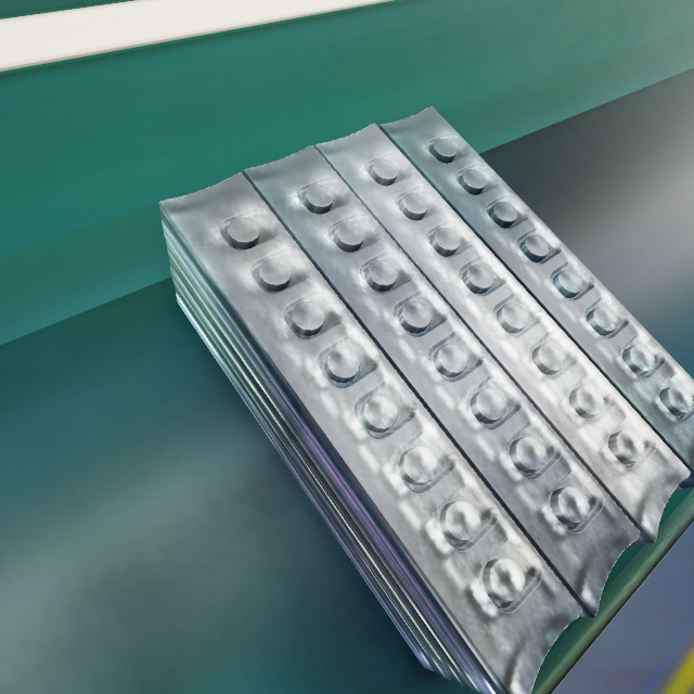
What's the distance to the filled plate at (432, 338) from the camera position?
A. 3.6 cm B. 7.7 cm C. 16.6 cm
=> C
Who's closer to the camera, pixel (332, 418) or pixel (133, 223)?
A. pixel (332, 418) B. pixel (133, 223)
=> A
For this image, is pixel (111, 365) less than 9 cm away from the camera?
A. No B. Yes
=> A
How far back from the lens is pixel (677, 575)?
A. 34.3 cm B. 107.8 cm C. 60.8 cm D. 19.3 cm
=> B
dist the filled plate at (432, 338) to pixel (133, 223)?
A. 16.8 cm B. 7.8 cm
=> A
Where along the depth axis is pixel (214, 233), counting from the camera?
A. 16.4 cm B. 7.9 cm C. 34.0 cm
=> A
